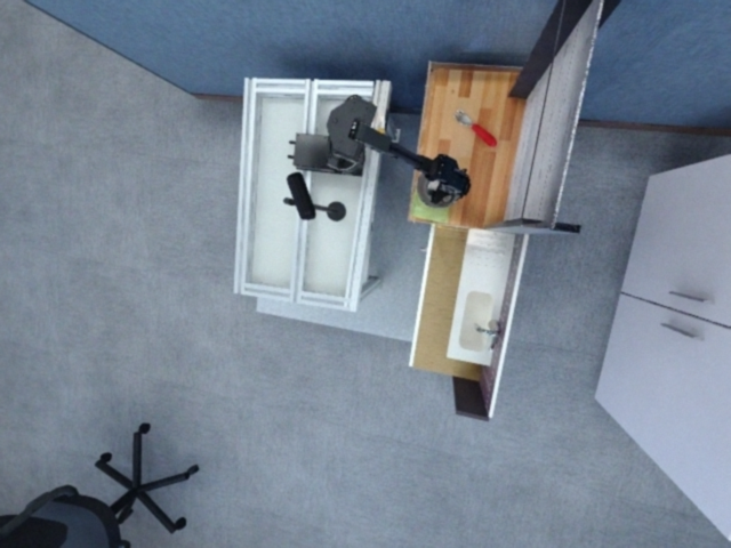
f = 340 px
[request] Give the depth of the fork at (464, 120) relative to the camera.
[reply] The depth is 35.7 inches.
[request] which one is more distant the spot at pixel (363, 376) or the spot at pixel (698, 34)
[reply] The spot at pixel (363, 376) lies farther out.
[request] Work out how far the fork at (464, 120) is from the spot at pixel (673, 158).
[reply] I get 38.6 inches.
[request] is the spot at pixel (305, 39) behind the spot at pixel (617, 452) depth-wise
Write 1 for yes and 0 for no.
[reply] 0
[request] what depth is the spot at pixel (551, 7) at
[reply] 28.1 inches, roughly.
